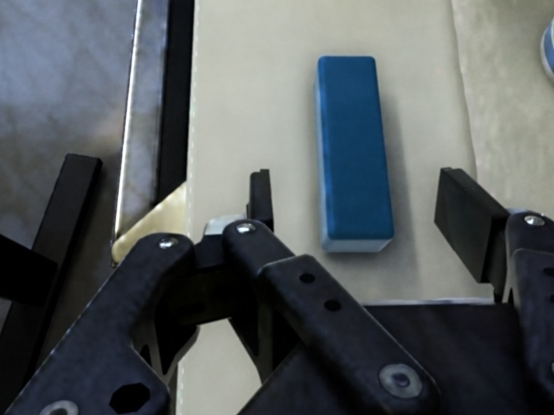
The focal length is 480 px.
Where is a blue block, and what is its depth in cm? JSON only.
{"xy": [340, 98], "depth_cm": 19.1}
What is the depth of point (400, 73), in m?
0.225
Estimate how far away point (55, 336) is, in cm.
98.1
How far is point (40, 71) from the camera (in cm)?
123.0
